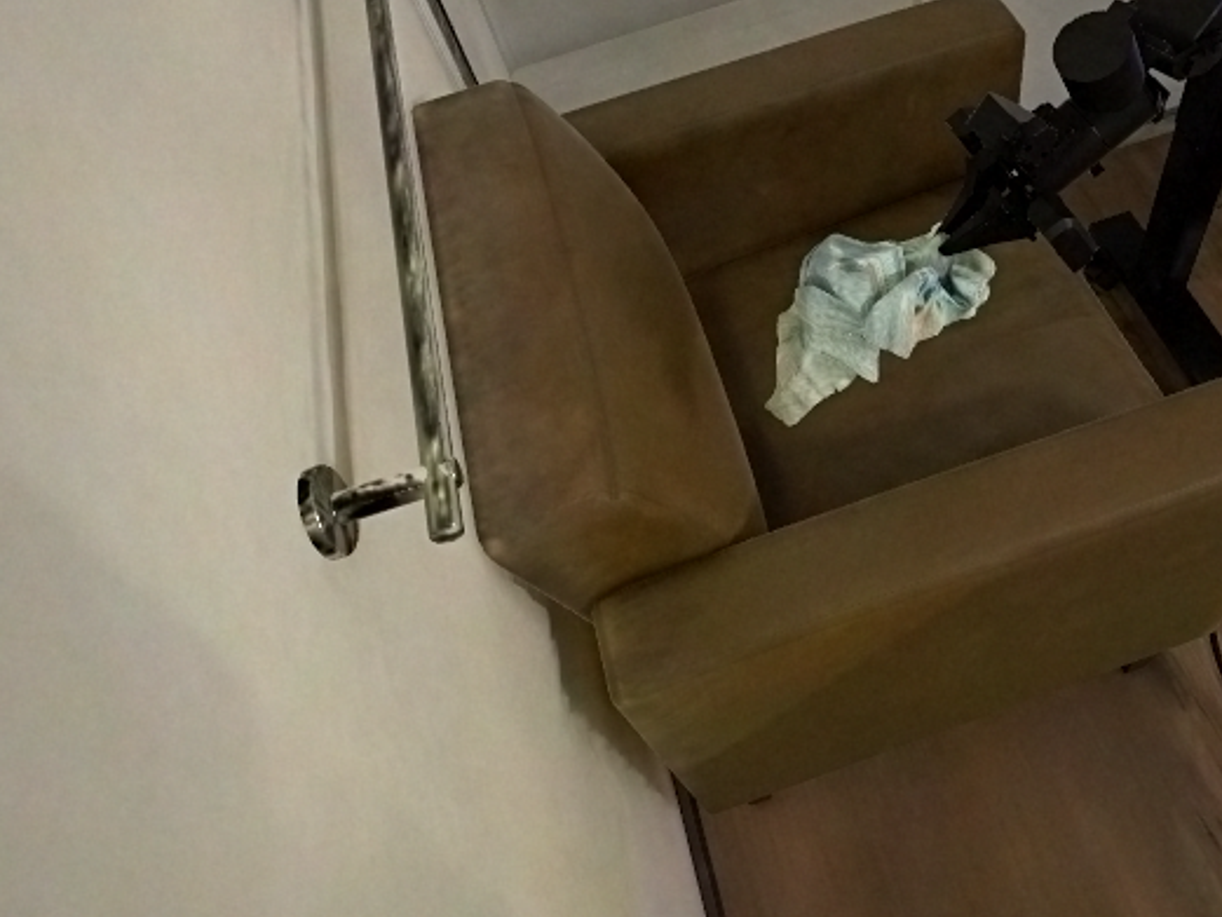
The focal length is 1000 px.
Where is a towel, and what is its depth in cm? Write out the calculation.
Pixel: (850, 291)
Edges: (818, 244), (891, 351)
Size in pixels = √((891 − 818)² + (351 − 244)²) = 130 px
Real size ≈ 10.7 cm
Depth = focal length × real size ÷ size in pixels = 1000 × 10.7 ÷ 130 = 82.3 cm
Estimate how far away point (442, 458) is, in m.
0.512
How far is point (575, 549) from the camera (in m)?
0.839
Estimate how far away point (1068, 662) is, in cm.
121.0
